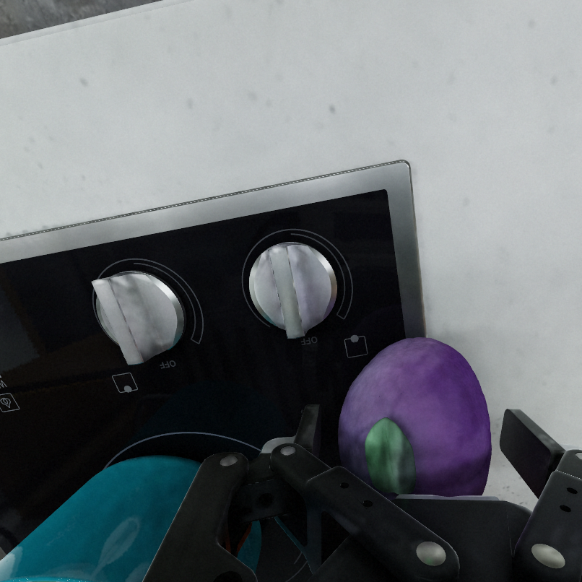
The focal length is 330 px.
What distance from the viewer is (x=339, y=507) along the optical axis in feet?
0.238

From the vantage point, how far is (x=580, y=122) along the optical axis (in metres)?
0.137

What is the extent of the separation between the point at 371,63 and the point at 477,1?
44 mm

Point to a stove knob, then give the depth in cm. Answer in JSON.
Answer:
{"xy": [133, 306], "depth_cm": 16.8}

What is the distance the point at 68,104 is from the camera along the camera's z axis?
0.176 meters

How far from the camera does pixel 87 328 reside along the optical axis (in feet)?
0.618

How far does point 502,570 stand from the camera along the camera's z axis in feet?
0.181

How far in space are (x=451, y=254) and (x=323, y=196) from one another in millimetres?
65

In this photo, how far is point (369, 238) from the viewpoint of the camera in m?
0.156

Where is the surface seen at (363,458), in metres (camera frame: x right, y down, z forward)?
(0.028, 0.063, 0.112)

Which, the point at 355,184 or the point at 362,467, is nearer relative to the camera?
the point at 362,467

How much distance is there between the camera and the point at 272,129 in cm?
16.2

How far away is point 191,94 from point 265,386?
132mm

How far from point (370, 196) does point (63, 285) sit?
151 mm

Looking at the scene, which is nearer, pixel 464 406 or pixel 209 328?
pixel 464 406

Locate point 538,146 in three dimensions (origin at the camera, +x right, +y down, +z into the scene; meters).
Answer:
(0.108, -0.060, 0.142)

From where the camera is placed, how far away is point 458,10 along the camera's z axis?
0.466 feet

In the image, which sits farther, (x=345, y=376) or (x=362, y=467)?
(x=345, y=376)
